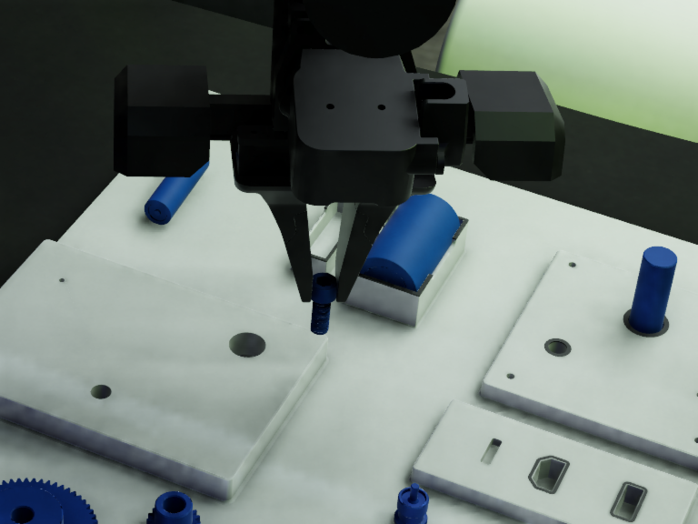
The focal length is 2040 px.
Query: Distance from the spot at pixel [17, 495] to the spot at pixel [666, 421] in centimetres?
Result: 29.2 cm
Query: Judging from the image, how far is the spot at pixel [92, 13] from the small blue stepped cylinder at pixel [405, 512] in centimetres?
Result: 43.2 cm
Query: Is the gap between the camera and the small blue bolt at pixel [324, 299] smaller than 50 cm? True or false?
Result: False
